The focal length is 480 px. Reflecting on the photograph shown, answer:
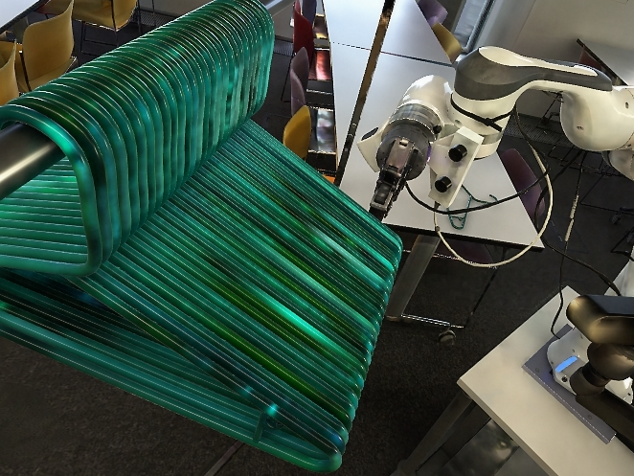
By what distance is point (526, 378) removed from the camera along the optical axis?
1.251 m

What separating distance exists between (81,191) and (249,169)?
20.7 centimetres

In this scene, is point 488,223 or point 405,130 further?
point 488,223

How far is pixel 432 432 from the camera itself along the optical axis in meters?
1.488

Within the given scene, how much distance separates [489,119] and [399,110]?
0.136 metres

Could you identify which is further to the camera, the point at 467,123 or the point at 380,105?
the point at 380,105

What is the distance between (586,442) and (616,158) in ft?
2.251

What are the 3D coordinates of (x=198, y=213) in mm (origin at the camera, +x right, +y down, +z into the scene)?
(-94, -20, 381)

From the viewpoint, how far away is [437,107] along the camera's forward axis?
76.0 centimetres

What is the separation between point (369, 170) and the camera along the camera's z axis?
1.828 metres

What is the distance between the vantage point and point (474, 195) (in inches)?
72.76

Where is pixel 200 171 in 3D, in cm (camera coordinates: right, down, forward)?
(-9.9, -5.6, 40.7)

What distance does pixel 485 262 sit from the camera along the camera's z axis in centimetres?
207.1

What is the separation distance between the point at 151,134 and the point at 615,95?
0.767m

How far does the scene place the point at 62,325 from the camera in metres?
0.401

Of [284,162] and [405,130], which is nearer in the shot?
[284,162]

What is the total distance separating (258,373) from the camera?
0.337 meters

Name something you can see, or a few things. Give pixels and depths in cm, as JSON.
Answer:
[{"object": "teal hanger", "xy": [278, 143], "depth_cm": 48.4}]
